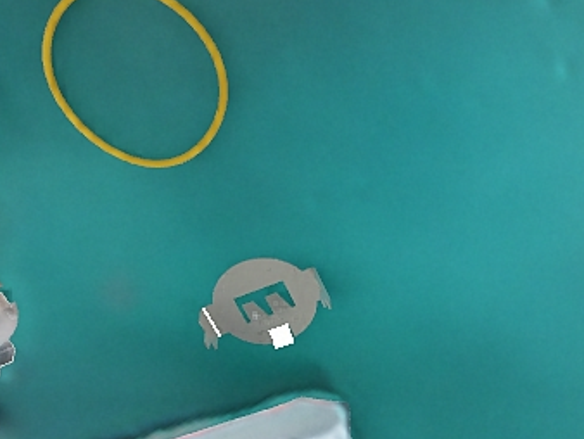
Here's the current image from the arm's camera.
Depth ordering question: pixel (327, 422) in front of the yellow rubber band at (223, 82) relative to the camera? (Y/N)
N.
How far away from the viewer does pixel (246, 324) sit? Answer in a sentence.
Pixel (246, 324) is at a depth of 159 millimetres.
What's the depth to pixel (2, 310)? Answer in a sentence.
The camera's distance to pixel (2, 310) comes out to 157 millimetres.
